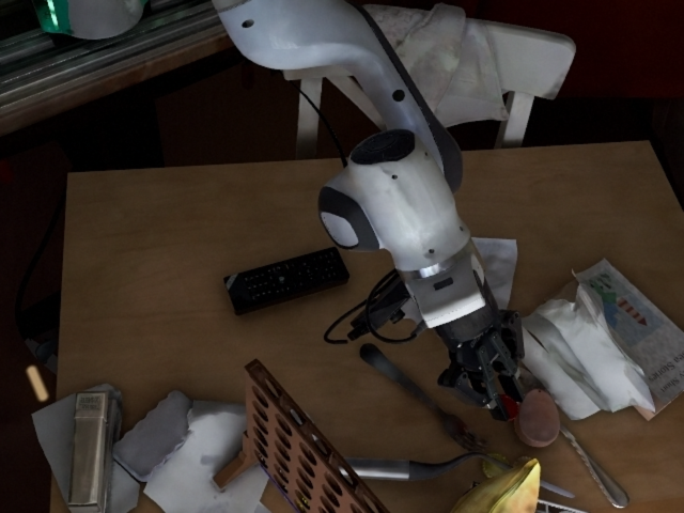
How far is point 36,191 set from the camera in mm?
2033

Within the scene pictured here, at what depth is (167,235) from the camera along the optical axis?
1095 mm

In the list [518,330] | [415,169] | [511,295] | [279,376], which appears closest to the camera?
[415,169]

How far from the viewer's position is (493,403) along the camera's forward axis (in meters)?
0.902

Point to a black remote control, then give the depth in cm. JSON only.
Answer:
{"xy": [249, 284], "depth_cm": 103.0}

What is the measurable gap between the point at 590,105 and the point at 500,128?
4.067 ft

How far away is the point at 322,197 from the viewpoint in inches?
34.79

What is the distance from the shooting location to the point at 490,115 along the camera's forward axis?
1242 mm

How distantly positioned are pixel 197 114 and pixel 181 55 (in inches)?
35.99

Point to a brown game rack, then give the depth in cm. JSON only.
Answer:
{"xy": [305, 455], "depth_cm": 71.5}

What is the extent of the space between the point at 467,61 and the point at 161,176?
1.587 feet

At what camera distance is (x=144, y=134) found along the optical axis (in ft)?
4.704

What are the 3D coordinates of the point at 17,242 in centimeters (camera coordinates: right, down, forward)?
(-79.3, -3.5, 194.3)

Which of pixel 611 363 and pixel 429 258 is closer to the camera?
pixel 429 258

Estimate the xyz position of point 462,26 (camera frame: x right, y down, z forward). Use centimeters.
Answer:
(17.3, -33.1, 114.2)

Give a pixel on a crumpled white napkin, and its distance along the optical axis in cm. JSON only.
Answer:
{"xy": [569, 330], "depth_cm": 100.6}

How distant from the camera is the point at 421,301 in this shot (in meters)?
0.801

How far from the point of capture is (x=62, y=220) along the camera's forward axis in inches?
78.35

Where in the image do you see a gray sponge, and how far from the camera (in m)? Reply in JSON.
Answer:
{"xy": [171, 414], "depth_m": 0.932}

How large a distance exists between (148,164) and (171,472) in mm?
750

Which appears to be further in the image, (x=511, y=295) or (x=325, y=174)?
(x=325, y=174)
